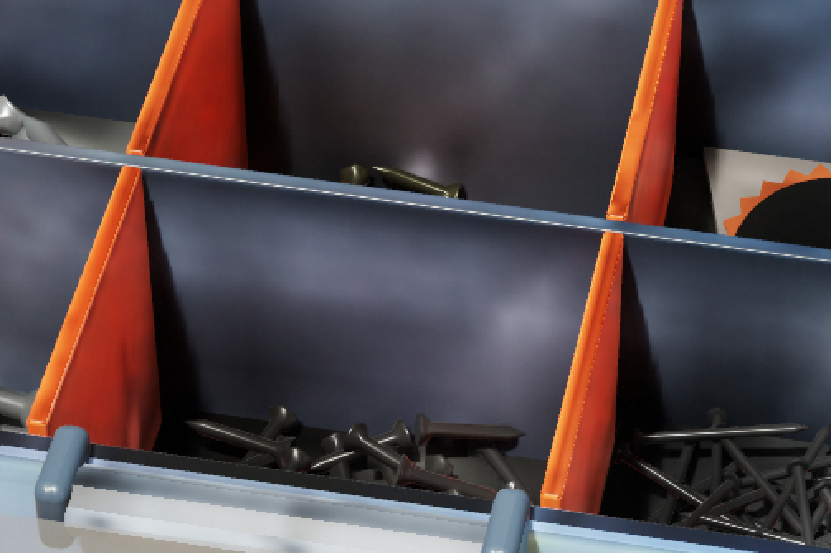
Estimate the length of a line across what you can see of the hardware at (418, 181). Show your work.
Physical size: about 1.1 cm
Opposite edges: (380, 173), (459, 191)
Size in the image = sqrt((459 - 380)^2 + (191 - 173)^2) = 81 px
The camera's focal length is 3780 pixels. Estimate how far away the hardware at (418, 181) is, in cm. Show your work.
Depth = focal length * physical size / size in the image = 3780 * 1.1 / 81 = 51.3 cm
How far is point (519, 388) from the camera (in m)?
0.47
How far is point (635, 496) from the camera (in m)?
0.46
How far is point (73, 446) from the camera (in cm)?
41.1
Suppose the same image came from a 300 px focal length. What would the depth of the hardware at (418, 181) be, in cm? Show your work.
Depth = focal length * physical size / size in the image = 300 * 1.1 / 81 = 4.1 cm
